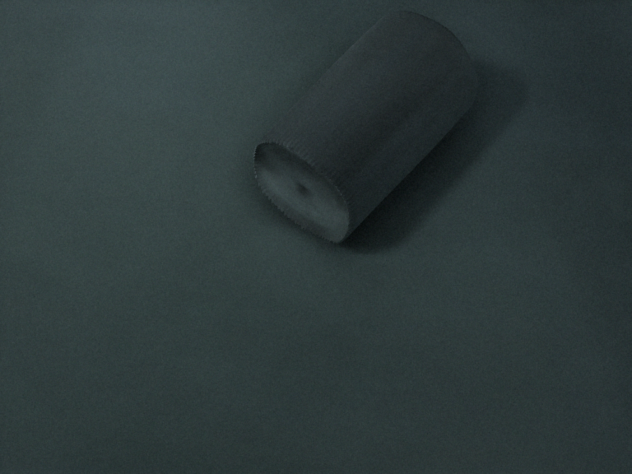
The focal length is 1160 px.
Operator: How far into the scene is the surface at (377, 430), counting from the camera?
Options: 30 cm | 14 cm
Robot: 30 cm
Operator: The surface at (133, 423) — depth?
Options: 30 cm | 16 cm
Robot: 30 cm
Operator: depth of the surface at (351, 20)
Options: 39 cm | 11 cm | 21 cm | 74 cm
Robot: 39 cm
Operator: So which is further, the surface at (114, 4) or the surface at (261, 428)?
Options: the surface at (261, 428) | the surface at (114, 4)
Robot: the surface at (114, 4)
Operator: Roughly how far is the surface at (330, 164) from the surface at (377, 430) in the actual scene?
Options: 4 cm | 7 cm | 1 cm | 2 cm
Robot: 7 cm
